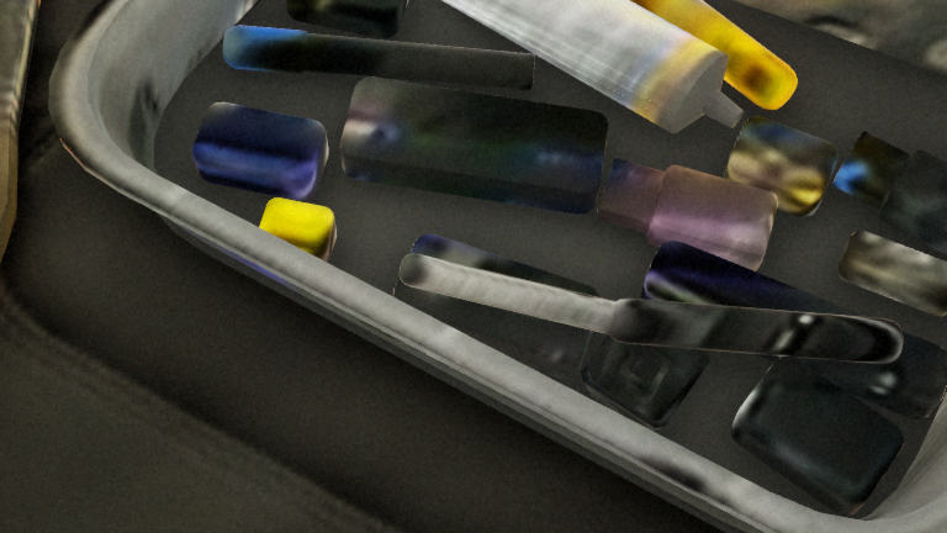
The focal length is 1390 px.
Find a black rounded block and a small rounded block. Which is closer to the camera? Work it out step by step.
Black rounded block: at (794, 433), depth: about 23.8 cm
Small rounded block: at (771, 165), depth: about 26.3 cm
Comparison: 23.8 < 26.3
Answer: black rounded block
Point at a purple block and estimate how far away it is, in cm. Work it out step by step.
Pixel: (742, 238)
Edges: (604, 189), (770, 233)
Apparent size = sqrt((770 - 604)^2 + (233 - 189)^2) = 172 px
True size: about 3.2 cm
Distance = focal length * true size / apparent size = 1390 * 3.2 / 172 = 25.9 cm
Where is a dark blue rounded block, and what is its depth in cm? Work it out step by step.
Pixel: (274, 158)
Edges: (196, 138), (325, 164)
Apparent size = sqrt((325 - 196)^2 + (164 - 138)^2) = 132 px
True size: about 2.5 cm
Distance = focal length * true size / apparent size = 1390 * 2.5 / 132 = 26.3 cm
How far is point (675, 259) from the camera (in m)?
0.254
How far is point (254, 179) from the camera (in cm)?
26.3
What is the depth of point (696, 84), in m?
0.262
